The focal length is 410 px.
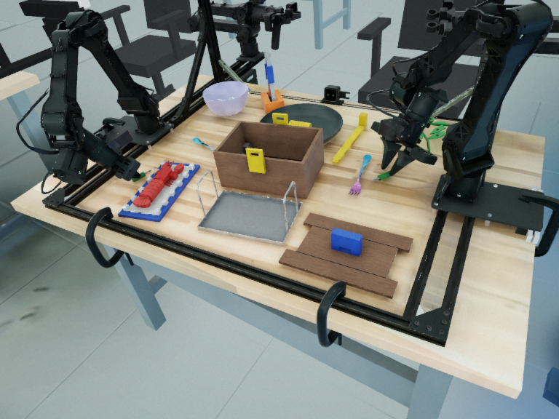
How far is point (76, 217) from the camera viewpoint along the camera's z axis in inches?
39.85

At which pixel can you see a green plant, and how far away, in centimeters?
(436, 135), 107.1 centimeters

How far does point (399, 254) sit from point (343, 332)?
0.207 metres

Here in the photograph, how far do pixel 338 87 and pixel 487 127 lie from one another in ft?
1.996

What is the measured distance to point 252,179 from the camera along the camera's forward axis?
1003 mm

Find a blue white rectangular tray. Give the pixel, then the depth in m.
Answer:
[185,176], 1.088 m

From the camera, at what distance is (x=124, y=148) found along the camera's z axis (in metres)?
1.229

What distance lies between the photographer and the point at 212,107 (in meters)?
1.305

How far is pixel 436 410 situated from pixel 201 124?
3.365 feet

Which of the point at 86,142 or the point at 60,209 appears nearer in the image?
the point at 86,142

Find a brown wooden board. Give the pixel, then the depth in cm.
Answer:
[370,265], 79.5 cm

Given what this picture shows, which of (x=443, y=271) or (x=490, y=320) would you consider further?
(x=443, y=271)

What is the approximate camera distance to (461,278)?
2.514 feet

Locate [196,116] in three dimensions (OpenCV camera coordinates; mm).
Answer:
(-283, -317, 1382)

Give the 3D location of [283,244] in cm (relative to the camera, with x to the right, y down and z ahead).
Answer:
(0.9, 7.5, 86.9)

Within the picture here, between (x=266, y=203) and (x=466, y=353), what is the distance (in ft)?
1.737

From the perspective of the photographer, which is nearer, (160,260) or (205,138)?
(160,260)

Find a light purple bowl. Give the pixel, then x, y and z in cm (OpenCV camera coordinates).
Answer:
(240, 93), at (-13.3, -39.5, 138.8)

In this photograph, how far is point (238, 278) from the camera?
0.819m

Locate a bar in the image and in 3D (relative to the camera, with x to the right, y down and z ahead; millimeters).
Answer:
(343, 150), at (175, -163, 1118)

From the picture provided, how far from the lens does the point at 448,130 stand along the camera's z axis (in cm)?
83.8

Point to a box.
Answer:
[276, 145]

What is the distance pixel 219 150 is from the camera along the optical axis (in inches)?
39.51
